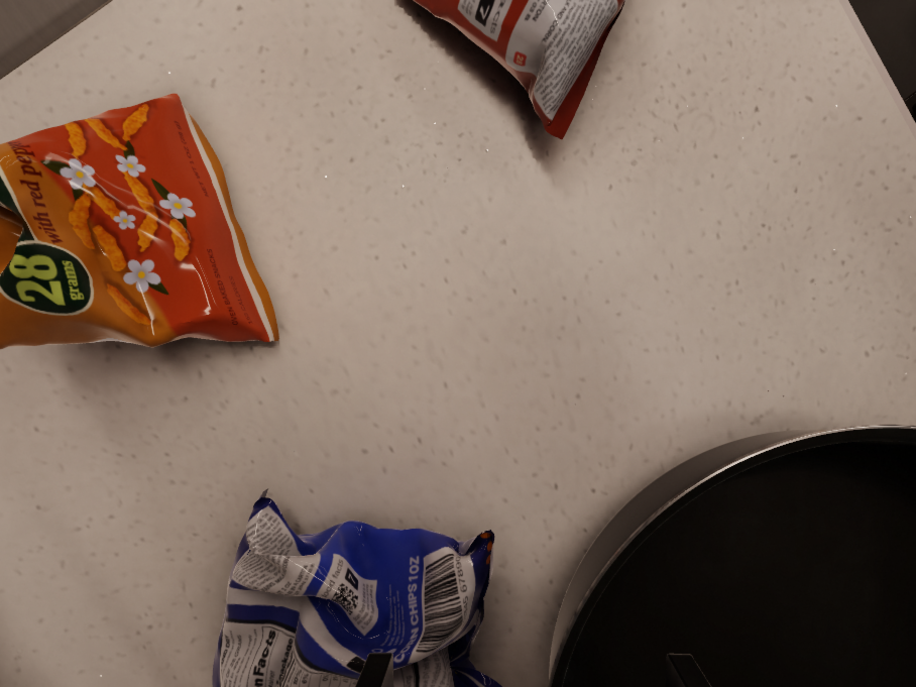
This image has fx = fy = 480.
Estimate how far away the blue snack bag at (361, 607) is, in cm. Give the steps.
True span ~ 12.2 cm
Edge pixels: (224, 615), (484, 601)
Apparent span = sqrt((484 - 224)**2 + (615 - 601)**2) = 260 px
Distance = focal length * true span / apparent span = 480 * 12.2 / 260 = 22.5 cm
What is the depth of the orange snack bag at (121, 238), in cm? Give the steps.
True span ~ 10.0 cm
Edge pixels: (115, 109), (127, 342)
Apparent span = sqrt((127 - 115)**2 + (342 - 109)**2) = 233 px
Distance = focal length * true span / apparent span = 480 * 10.0 / 233 = 20.6 cm
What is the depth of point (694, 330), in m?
0.251
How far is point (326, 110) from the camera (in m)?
0.240
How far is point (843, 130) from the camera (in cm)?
24.3
